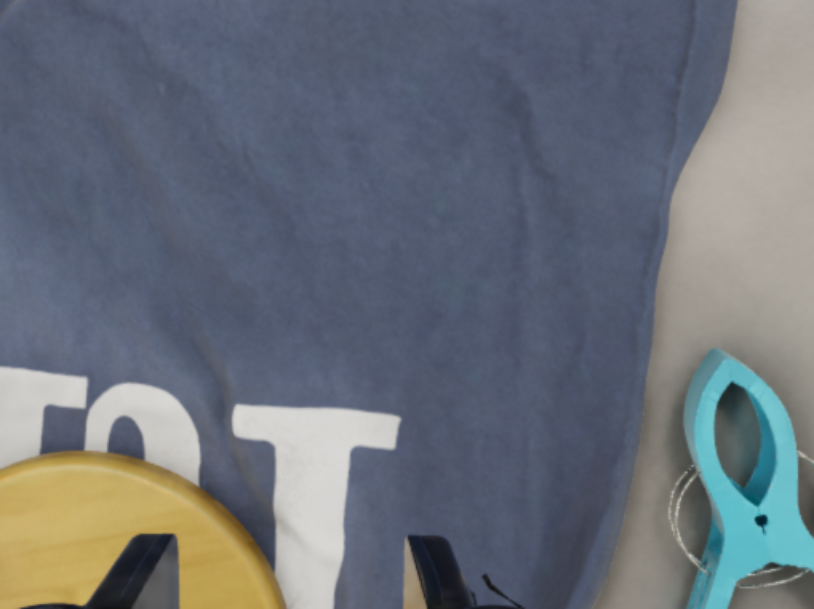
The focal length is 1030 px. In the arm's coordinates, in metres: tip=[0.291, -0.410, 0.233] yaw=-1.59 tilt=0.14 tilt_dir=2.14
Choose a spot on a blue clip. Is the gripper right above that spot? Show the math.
Blue clip: at (765, 513)
Where the gripper would land: (391, 347)
Offset right in the picture ≈ 0.133 m
Offset up in the picture ≈ -0.053 m
Picture right, in the arm's axes = (cos(yaw), sin(yaw)) = (cos(-1.59), sin(-1.59)) = (-0.019, -1.000)
Picture up, in the arm's axes = (-sin(yaw), cos(yaw)) = (1.000, -0.019)
Move = offset right * picture right + offset up * picture up = 0.133 * (-0.019, -1.000) + (-0.053) * (1.000, -0.019) = (-0.056, -0.132) m
Goal = tip + move = (0.291, -0.410) + (-0.056, -0.132) = (0.235, -0.542) m
Distance to move = sqrt((-0.056)^2 + (-0.132)^2) = 0.143 m
Lined up (within 0.02 m)? 0.143 >= 0.02, so no
